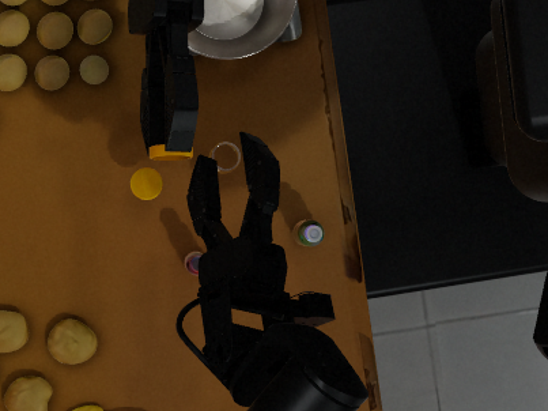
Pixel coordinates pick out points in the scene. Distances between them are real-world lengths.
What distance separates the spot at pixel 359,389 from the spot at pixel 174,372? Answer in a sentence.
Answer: The spot at pixel 174,372 lies at a distance from the spot at pixel 359,389 of about 53 cm.
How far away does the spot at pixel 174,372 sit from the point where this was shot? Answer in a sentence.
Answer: Looking through the camera, the spot at pixel 174,372 is about 136 cm away.
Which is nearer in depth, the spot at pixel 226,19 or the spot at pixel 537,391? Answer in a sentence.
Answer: Of the spot at pixel 226,19 and the spot at pixel 537,391, nearest the camera position is the spot at pixel 226,19.
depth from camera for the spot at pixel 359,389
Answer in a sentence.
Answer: The spot at pixel 359,389 lies at roughly 87 cm from the camera.
